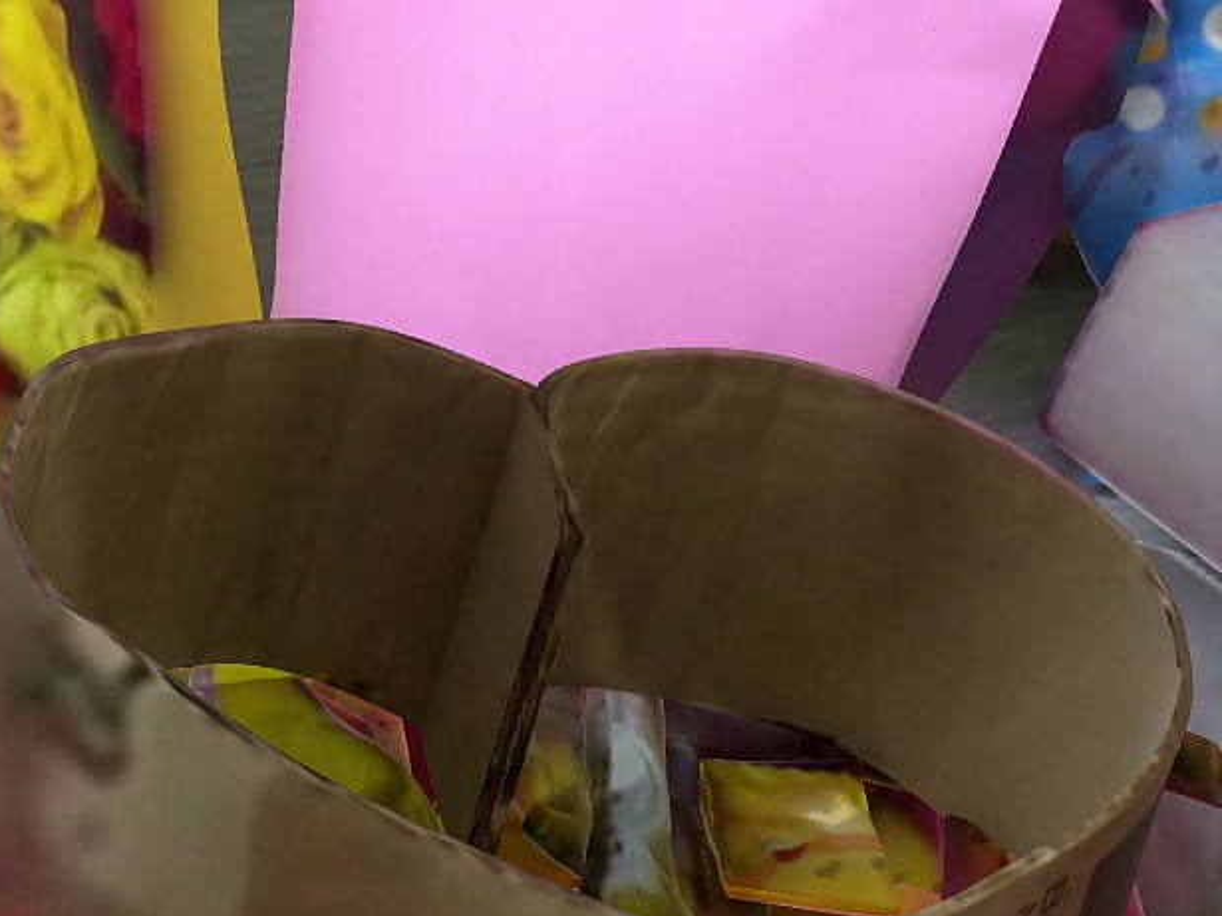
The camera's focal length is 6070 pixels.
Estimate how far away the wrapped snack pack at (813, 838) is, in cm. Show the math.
Physical span ≈ 2.7 cm
Opposite edges: (707, 838), (878, 838)
Span in pixels = 878 − 707 = 171 px
Depth = focal length × physical span / span in pixels = 6070 × 2.7 / 171 = 95.8 cm
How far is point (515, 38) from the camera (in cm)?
103.7
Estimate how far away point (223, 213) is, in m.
1.140
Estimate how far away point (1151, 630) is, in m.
0.920
